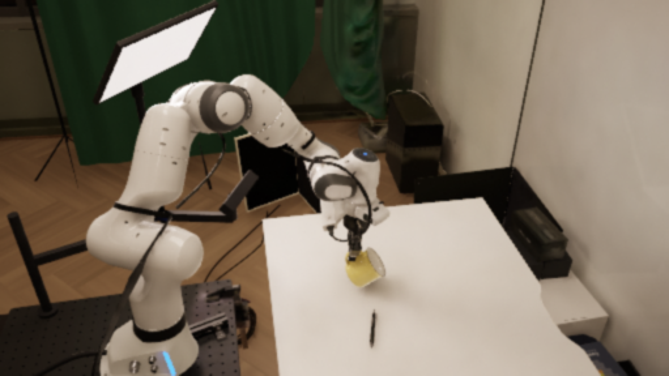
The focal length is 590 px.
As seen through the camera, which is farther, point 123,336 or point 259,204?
point 259,204

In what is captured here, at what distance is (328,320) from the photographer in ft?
5.417

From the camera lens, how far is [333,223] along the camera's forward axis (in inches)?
60.95

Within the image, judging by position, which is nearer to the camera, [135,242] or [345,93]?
[135,242]

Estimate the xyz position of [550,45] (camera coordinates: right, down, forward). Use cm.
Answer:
(80.2, -53.1, 220.1)

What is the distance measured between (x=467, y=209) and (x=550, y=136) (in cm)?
47.0

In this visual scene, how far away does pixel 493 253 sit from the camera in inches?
74.43

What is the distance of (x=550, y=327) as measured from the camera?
5.344 feet

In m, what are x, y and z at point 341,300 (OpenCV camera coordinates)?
(0.021, 0.327, 1.715)

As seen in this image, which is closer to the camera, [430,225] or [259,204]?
[430,225]

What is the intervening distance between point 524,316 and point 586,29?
98.0 cm

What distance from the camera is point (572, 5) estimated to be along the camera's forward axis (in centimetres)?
203.0

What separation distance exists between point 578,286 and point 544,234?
0.713 ft

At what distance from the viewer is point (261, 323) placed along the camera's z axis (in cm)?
262.4

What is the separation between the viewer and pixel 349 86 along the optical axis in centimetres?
338.5

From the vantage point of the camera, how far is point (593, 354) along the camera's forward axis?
181.0cm

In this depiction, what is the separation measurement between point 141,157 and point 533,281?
119.8 centimetres
